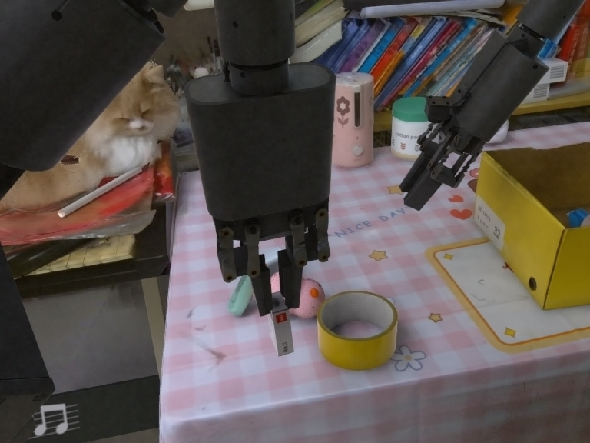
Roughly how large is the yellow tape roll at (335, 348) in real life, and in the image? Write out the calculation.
Physical size ~ 9.1 cm
Edge pixels: (357, 290), (357, 370)
Size in the image = 370 - 290 = 80 px
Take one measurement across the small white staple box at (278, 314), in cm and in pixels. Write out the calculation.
Physical size ~ 6.0 cm
Edge pixels: (275, 292), (284, 354)
Size in the image = sqrt((284 - 275)**2 + (354 - 292)**2) = 63 px
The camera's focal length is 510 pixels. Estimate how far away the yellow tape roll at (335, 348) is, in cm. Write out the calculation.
Depth = focal length * physical size / size in the image = 510 * 9.1 / 80 = 58.0 cm
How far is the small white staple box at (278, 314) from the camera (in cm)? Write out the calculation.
Depth = focal length * physical size / size in the image = 510 * 6.0 / 63 = 48.6 cm
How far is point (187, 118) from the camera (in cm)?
109.7
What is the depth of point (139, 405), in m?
1.043
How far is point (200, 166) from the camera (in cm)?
34.4
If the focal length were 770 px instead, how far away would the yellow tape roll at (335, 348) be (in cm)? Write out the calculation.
Depth = focal length * physical size / size in the image = 770 * 9.1 / 80 = 87.6 cm
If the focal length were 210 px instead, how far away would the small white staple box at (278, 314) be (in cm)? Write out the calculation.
Depth = focal length * physical size / size in the image = 210 * 6.0 / 63 = 20.0 cm
